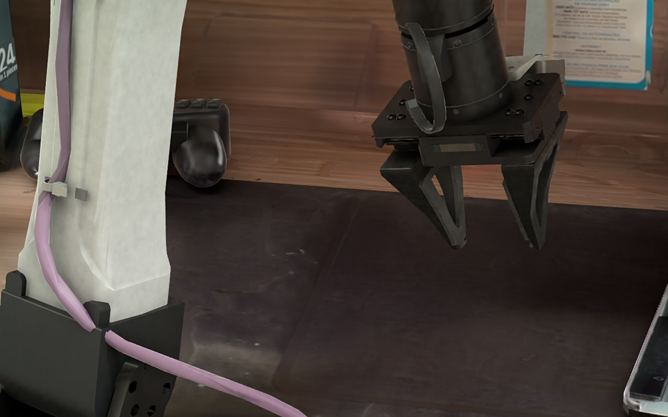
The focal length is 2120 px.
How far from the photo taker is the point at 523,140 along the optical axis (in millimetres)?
1240

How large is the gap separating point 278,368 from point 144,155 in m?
0.32

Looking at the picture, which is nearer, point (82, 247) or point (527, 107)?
point (82, 247)

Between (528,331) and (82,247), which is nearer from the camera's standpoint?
(82,247)

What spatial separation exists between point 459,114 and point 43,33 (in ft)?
1.70

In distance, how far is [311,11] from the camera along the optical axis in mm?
1589

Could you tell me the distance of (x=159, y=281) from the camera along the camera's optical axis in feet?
3.40

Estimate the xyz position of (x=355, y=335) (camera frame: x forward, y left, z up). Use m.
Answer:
(1.330, -0.013, -0.080)

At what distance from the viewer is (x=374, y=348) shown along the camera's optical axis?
1316 mm

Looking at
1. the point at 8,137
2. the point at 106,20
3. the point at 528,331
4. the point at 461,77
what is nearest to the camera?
the point at 106,20

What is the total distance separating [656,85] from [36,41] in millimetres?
480

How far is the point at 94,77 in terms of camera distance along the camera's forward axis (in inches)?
38.77

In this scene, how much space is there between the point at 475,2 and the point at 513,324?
0.23 metres

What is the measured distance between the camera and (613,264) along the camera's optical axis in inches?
55.05

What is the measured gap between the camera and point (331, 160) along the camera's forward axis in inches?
61.00

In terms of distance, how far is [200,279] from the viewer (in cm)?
139.7

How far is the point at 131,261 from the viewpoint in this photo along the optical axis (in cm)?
101.7

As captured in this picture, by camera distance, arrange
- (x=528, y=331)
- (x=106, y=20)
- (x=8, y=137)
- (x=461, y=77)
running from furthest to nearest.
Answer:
(x=8, y=137), (x=528, y=331), (x=461, y=77), (x=106, y=20)

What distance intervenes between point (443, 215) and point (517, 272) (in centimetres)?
12.3

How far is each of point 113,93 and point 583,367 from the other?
426 millimetres

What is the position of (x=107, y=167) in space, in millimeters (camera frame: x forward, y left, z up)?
(995, 106, 19)

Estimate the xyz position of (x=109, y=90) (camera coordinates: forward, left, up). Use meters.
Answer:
(0.983, 0.104, 0.055)
